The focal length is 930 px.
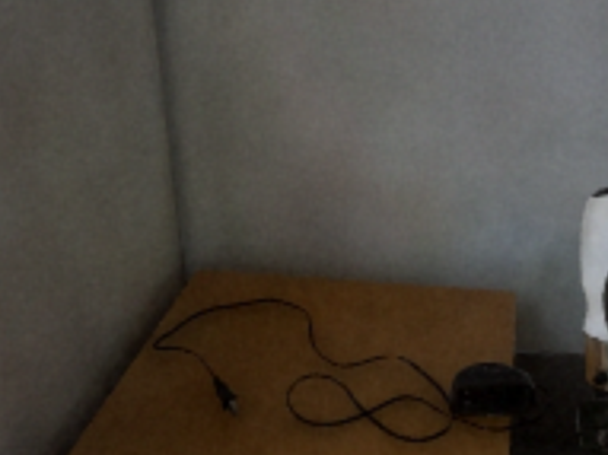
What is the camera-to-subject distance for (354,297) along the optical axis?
1322 mm

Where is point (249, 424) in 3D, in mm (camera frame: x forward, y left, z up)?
(1067, 60, -226)

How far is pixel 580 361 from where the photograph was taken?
1293 millimetres

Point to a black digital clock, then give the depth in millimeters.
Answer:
(488, 399), 1050 millimeters

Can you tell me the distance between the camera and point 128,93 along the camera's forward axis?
1.260m

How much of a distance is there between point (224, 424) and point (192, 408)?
5.2cm

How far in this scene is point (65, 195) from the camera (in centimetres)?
108.8

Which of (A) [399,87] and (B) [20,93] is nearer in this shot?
(B) [20,93]

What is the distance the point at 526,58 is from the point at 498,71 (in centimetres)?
4.2

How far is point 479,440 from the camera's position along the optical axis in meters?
1.016

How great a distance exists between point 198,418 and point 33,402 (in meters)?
0.179

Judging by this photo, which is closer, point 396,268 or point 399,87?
point 399,87

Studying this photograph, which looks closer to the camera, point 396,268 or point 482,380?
point 482,380

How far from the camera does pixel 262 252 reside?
1.471 metres

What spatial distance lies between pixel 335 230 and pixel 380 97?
8.86 inches

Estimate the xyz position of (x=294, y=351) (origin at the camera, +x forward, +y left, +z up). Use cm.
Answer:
(120.2, 1.0, -16.1)

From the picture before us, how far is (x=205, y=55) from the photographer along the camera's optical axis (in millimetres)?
1355

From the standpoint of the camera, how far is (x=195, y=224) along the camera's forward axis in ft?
4.847
